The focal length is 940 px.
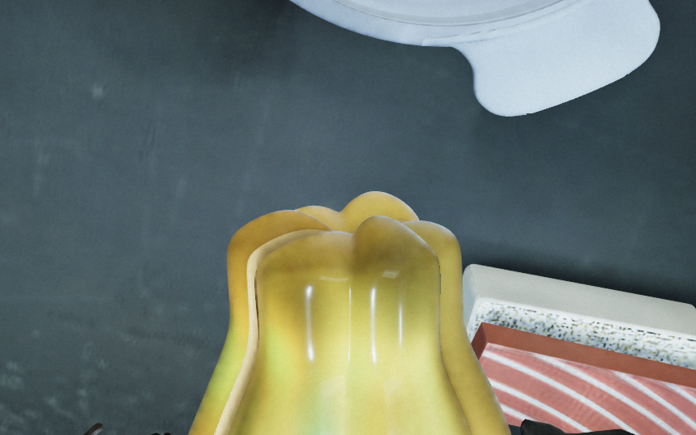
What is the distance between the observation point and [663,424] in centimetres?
25.8

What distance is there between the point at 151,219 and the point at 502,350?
104 mm

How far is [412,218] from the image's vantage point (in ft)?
0.48

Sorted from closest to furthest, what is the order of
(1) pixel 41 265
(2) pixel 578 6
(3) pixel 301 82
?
(2) pixel 578 6
(3) pixel 301 82
(1) pixel 41 265

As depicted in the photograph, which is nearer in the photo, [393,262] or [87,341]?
[393,262]

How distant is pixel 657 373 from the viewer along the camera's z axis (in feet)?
0.83

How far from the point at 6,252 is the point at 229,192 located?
67 millimetres

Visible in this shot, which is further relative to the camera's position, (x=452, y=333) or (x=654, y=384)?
(x=654, y=384)

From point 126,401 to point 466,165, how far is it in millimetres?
128

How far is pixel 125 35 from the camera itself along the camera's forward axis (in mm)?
242

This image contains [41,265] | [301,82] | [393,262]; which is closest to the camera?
[393,262]

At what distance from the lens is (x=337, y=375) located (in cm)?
12.8

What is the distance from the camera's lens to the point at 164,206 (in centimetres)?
26.3

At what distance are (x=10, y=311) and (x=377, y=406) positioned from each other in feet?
0.60

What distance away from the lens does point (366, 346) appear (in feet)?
0.41

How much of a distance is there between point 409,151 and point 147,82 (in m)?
0.07

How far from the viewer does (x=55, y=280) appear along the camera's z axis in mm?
271

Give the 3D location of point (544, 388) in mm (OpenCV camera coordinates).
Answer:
(53, 46, 250)

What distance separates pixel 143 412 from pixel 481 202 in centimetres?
12.4

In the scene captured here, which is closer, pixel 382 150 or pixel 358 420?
pixel 358 420

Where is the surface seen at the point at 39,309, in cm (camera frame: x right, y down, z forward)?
(-9.1, 2.7, 27.5)

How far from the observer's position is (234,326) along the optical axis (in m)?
0.14

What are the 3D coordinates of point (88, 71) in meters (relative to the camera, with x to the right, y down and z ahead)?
(-0.068, -0.038, 0.246)
